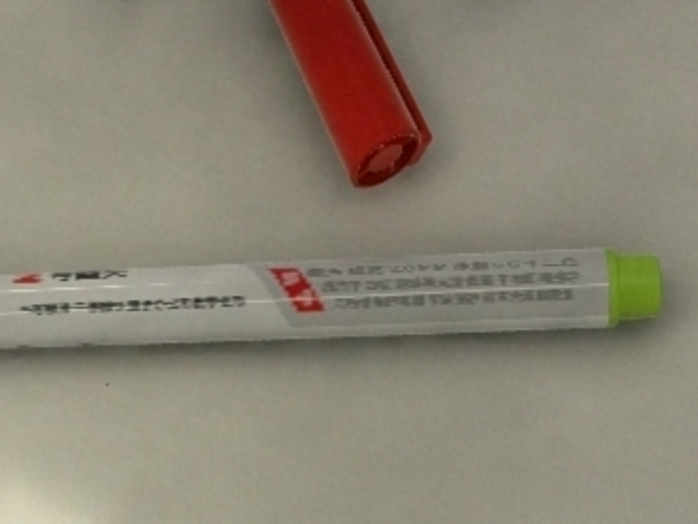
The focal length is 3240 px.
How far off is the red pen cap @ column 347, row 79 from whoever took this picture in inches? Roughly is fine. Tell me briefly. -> 18 inches from the camera.
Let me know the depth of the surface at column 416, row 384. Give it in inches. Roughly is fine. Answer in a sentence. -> It's roughly 18 inches from the lens.
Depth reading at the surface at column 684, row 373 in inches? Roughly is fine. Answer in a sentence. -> I'd estimate 18 inches.
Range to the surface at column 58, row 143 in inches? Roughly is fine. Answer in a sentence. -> It's about 19 inches away.
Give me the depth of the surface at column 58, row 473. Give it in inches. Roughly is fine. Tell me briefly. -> Roughly 17 inches from the viewpoint.
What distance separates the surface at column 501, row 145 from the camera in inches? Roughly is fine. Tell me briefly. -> 19 inches.
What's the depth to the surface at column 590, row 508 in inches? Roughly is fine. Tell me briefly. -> 17 inches from the camera.
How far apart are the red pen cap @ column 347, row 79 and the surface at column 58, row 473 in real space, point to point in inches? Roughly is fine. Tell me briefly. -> Roughly 3 inches.
